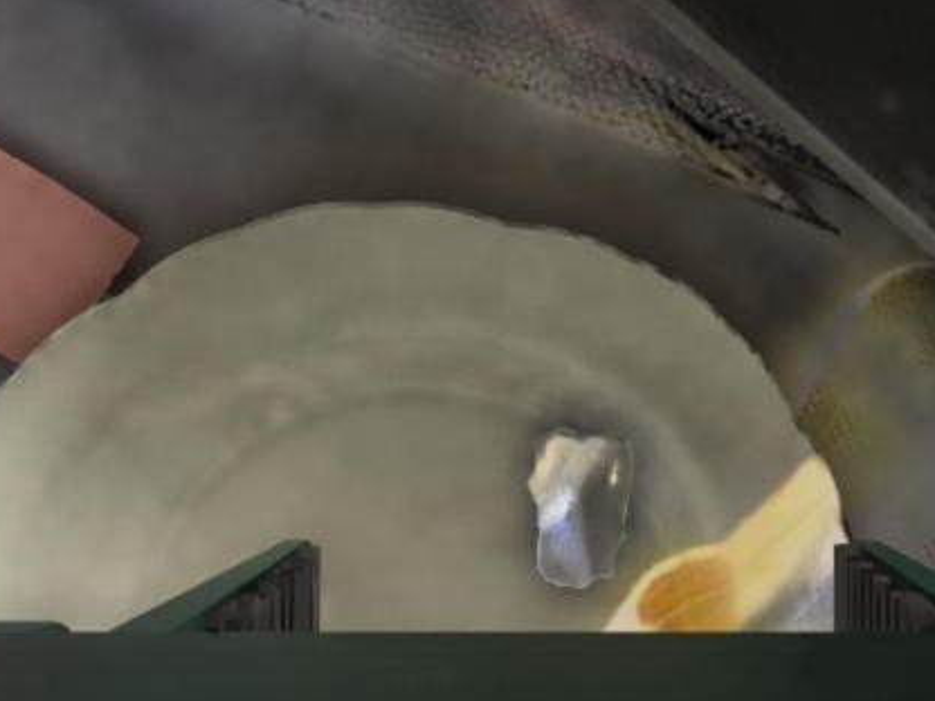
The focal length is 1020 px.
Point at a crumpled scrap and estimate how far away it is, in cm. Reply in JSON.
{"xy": [567, 461], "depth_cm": 26.0}
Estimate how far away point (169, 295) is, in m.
0.236
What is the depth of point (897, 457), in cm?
29.7
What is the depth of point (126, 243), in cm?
25.1
